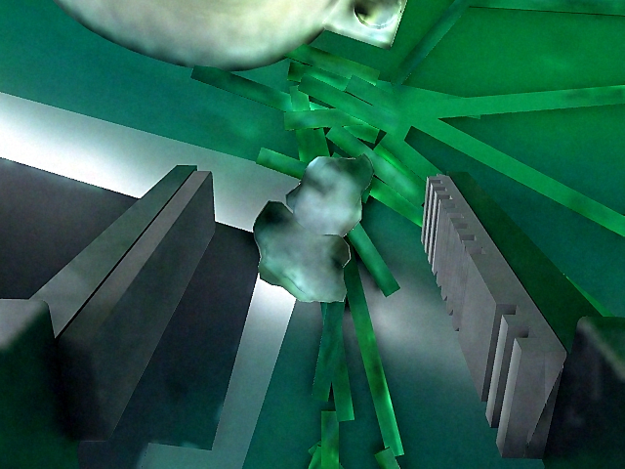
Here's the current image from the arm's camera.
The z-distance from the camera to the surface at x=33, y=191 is 12 cm.
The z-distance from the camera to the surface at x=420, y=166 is 11 cm.
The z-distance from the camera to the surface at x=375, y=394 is 12 cm.
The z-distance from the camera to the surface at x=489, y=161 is 11 cm.
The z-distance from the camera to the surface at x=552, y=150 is 11 cm.
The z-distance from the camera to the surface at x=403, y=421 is 12 cm.
